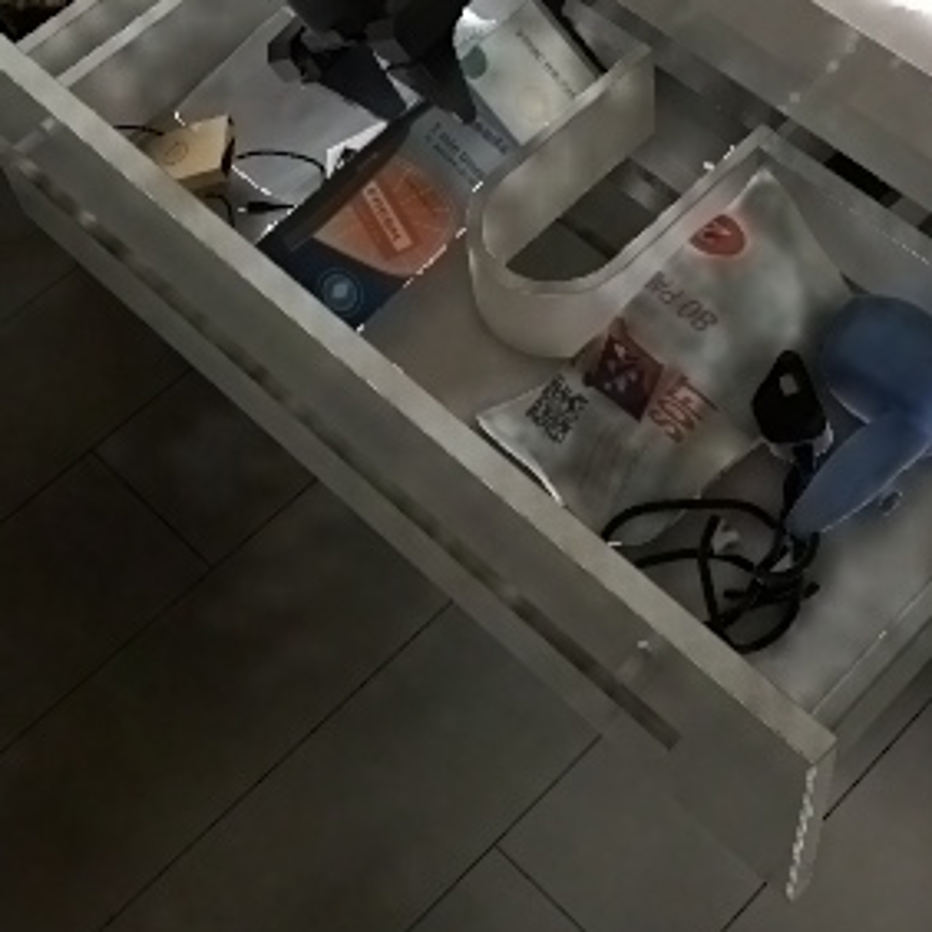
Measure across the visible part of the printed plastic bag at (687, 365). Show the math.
Actual span ≈ 12.1 cm
Edge pixels: (631, 301), (757, 445)
Span in the image = √((757 − 631)² + (445 − 301)²) = 191 px
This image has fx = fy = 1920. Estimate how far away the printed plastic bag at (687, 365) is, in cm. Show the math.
Distance = focal length × actual span / span in the image = 1920 × 12.1 / 191 = 121.6 cm
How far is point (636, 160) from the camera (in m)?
1.427
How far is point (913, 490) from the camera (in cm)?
121.2
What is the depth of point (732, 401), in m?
1.210
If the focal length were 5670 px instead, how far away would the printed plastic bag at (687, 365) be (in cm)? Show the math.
Distance = focal length × actual span / span in the image = 5670 × 12.1 / 191 = 359.2 cm
